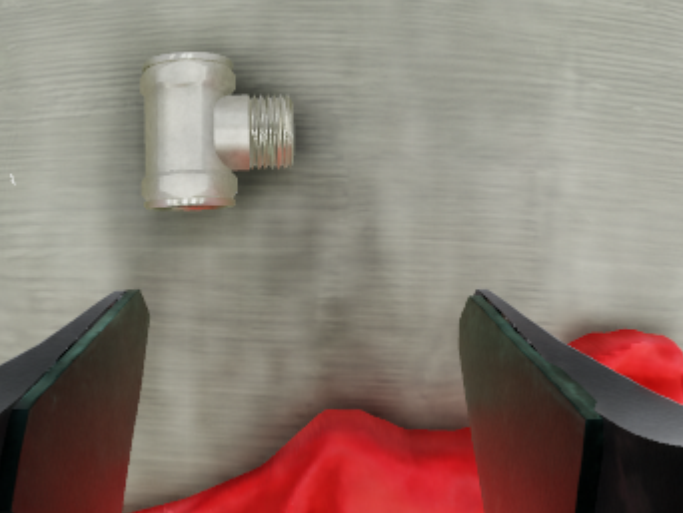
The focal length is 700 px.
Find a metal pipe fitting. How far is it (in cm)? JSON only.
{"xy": [202, 158], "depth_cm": 17.8}
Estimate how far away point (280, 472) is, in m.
0.20
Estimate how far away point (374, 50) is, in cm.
19.5
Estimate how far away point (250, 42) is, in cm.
19.6
